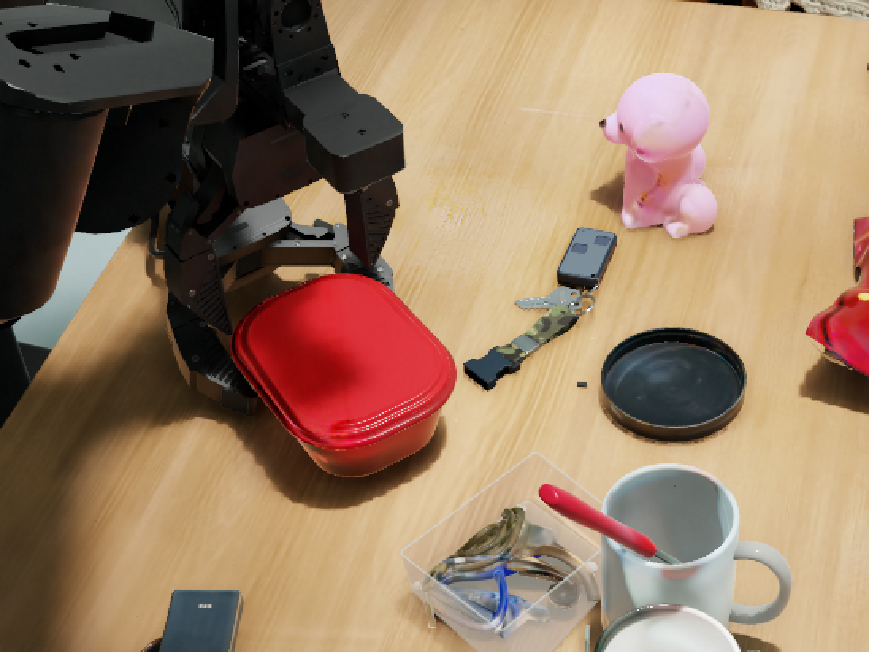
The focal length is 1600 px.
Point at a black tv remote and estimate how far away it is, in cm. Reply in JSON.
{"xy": [200, 633], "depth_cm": 94.5}
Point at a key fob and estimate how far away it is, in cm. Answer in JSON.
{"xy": [573, 268], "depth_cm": 119.2}
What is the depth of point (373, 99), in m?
0.941
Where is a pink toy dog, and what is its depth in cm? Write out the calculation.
Position in the image: (674, 184)
Edges: (650, 74), (663, 226)
Size in pixels = sqrt((663 - 650)^2 + (226 - 74)^2) = 153 px
True size: about 12.0 cm
Distance from the camera = focal length * true size / size in pixels = 1600 * 12.0 / 153 = 125.5 cm
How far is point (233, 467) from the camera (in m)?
1.083
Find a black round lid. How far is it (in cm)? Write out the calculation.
Position in the image: (669, 400)
Edges: (601, 384), (746, 384)
Size in pixels = 746 - 601 = 145 px
True size: about 10.1 cm
Distance from the camera = focal length * true size / size in pixels = 1600 * 10.1 / 145 = 111.4 cm
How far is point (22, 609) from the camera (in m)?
1.004
